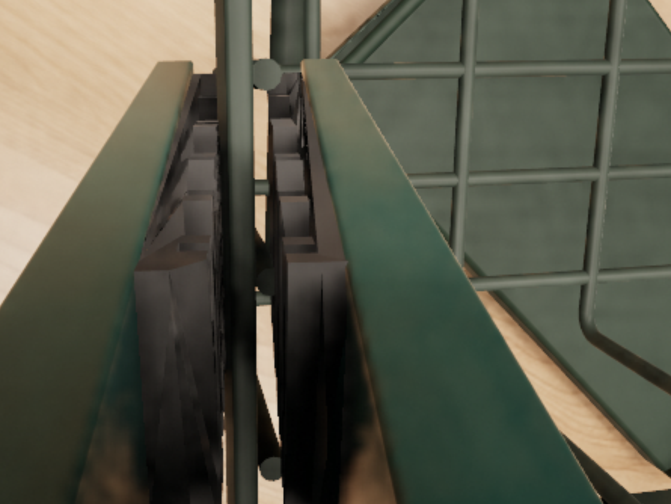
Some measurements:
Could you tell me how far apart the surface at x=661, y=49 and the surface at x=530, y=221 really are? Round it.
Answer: 7 centimeters
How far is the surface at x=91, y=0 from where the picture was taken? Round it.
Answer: 22 centimeters
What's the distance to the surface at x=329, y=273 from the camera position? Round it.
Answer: 4 centimeters
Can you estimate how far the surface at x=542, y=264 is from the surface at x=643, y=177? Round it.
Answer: 13 centimeters
